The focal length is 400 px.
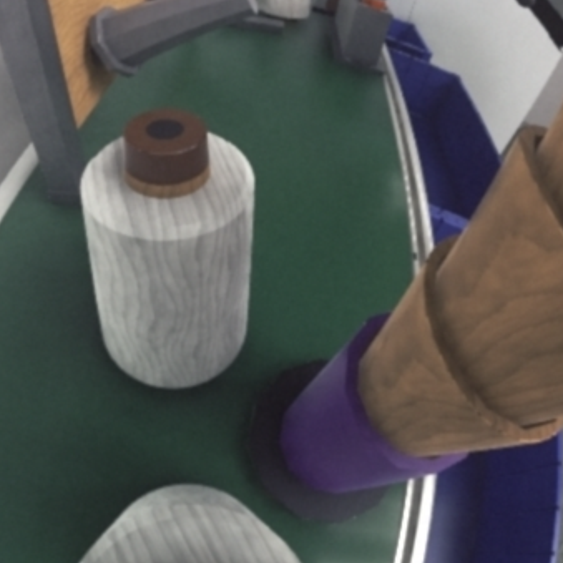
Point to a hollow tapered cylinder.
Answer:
[510,352]

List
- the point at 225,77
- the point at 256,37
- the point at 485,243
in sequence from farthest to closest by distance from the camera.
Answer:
1. the point at 256,37
2. the point at 225,77
3. the point at 485,243

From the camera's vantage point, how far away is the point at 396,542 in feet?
0.578

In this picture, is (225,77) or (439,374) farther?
(225,77)

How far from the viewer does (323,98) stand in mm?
385

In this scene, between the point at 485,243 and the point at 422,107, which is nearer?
the point at 485,243

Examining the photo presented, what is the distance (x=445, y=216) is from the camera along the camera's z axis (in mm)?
426

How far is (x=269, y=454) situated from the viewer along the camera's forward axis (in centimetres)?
17.8

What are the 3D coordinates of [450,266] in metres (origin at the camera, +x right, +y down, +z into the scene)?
(0.035, -0.004, 0.078)

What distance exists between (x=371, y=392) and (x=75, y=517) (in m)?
0.151

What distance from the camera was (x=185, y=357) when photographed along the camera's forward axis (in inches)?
6.35

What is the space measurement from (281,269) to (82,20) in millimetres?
200

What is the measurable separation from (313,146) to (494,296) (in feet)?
0.962

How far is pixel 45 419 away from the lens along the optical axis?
168 millimetres

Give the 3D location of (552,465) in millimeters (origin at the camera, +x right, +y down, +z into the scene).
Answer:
(279, 153, 303)

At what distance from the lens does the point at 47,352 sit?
188 mm

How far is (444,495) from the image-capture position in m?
0.376

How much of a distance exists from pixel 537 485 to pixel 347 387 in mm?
352
